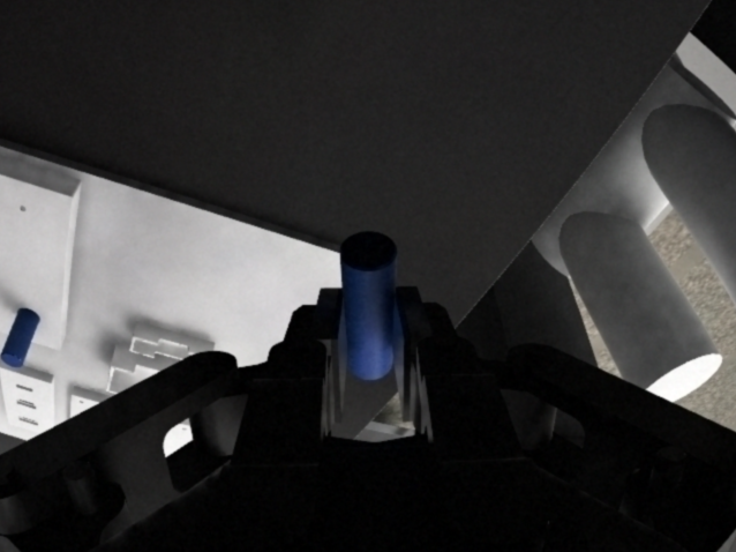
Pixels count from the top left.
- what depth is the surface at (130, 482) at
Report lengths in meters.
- The surface at (130, 482) sits about 0.086 meters away.
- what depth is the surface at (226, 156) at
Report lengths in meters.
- The surface at (226, 156) sits about 0.264 meters away.
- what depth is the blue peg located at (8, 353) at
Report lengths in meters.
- The blue peg located at (8, 353) sits about 0.289 meters away.
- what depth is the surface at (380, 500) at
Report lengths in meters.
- The surface at (380, 500) sits about 0.072 meters away.
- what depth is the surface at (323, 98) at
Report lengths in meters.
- The surface at (323, 98) sits about 0.244 meters away.
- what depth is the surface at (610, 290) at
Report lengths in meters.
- The surface at (610, 290) sits about 0.539 meters away.
